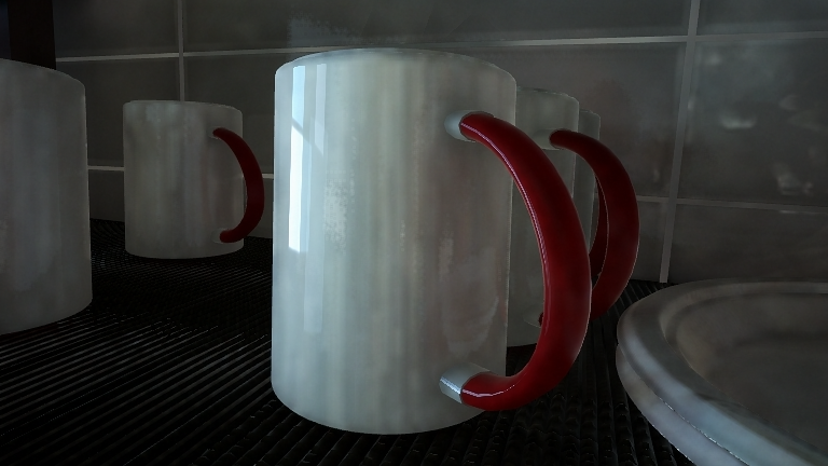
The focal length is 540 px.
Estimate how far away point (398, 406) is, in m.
0.15
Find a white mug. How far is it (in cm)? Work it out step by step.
Location: (391, 261)
Opposite edges: (431, 50), (431, 430)
Size in the image = 430 − 50 = 380 px
Real size ≈ 10.5 cm
Distance from the camera = focal length × real size ÷ size in the image = 540 × 10.5 ÷ 380 = 14.9 cm
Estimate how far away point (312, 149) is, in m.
0.15
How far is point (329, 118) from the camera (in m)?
0.15
